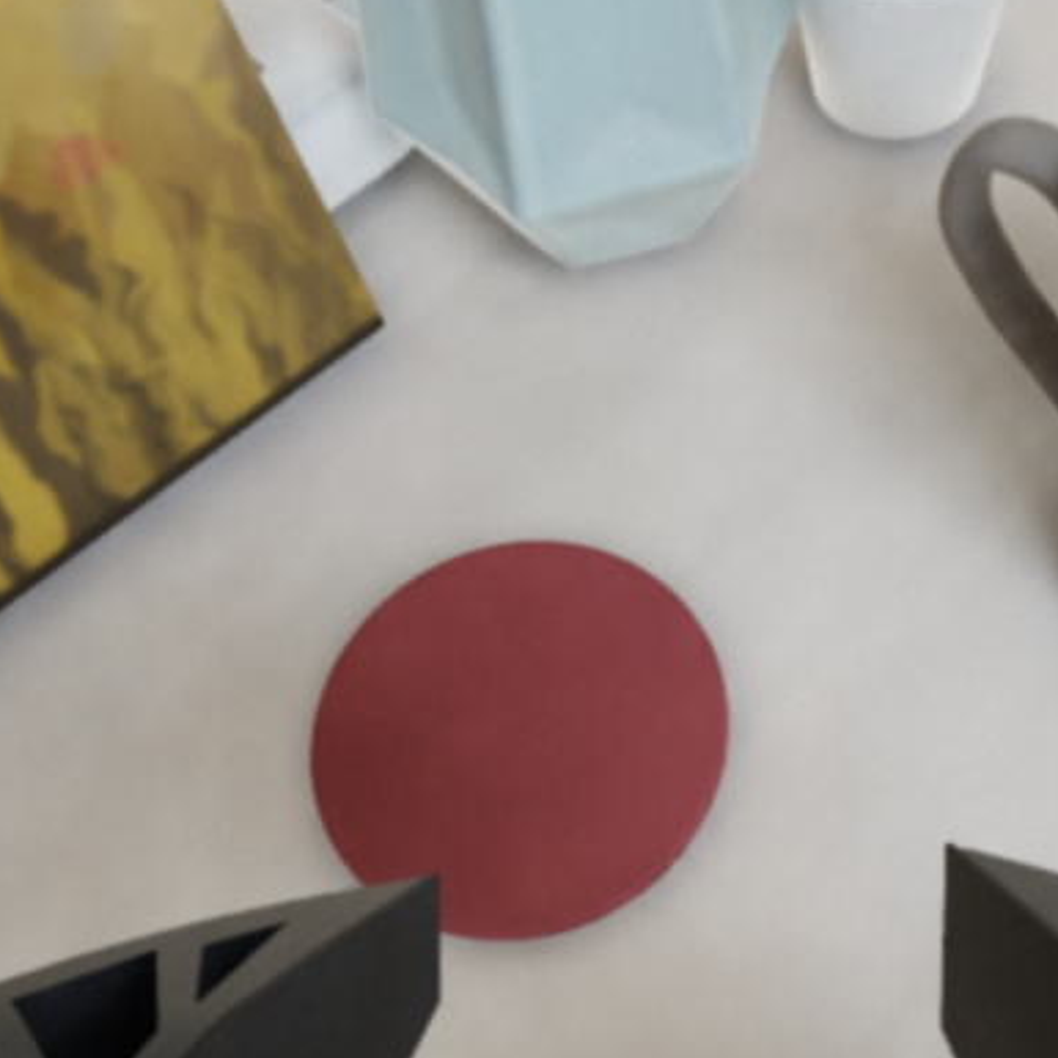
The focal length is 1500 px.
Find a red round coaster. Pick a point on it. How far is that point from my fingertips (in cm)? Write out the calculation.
Where the fingertips would meet: at (687, 935), depth ≈ 12.0 cm
Red round coaster: at (526, 776), depth ≈ 31.0 cm
Ahead = object depth - fingertip depth = 31.0 - 12.0 = 19.0 cm
Right of the fingertips ≈ -3.2 cm
Down from the fingertips ≈ 3.1 cm
Total distance = √(ahead² + right² + down²) = √(19.0² + (-3.2)² + 3.1²) = 19.5 cm
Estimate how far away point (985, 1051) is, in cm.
11.0
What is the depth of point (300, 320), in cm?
36.3
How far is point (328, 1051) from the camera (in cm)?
9.8
